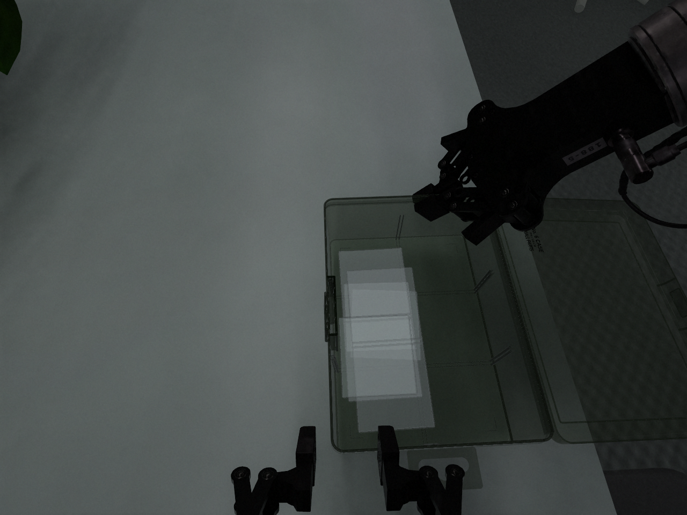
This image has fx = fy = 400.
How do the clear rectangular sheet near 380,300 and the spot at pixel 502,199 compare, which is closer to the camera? The spot at pixel 502,199
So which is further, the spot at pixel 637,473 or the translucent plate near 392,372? The spot at pixel 637,473
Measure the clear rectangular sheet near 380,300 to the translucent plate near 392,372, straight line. About 4.9cm
